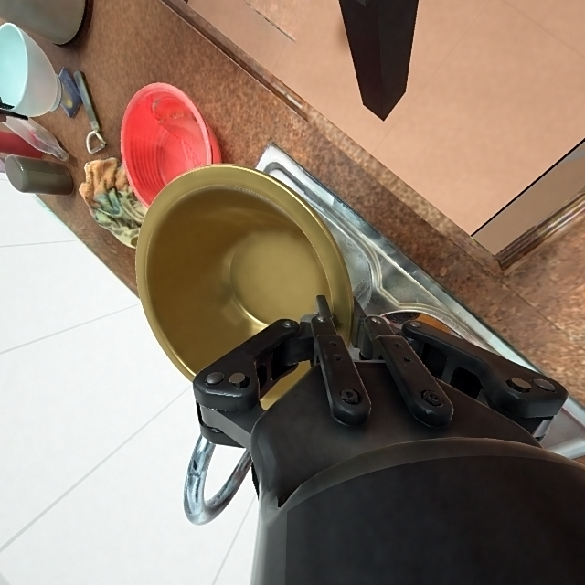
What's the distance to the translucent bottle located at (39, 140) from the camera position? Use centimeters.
61.0 centimeters or so.
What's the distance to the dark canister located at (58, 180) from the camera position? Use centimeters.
64.5 centimeters or so.
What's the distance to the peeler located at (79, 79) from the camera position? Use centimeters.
55.0 centimeters or so.
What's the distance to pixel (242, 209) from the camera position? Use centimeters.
21.3 centimeters or so.
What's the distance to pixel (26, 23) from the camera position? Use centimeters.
46.9 centimeters or so.
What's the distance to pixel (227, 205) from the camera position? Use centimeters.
20.3 centimeters or so.
